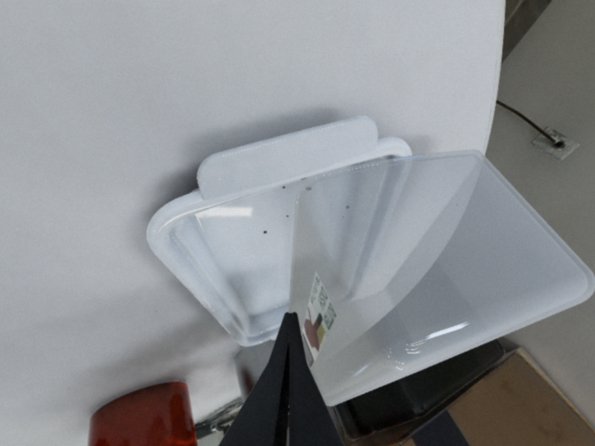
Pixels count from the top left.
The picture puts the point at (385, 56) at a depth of 0.086 metres.
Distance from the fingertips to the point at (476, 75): 0.139 metres.
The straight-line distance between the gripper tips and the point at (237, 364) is 0.165 metres.
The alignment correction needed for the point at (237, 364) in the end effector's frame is 0.062 metres left and 0.136 metres down.
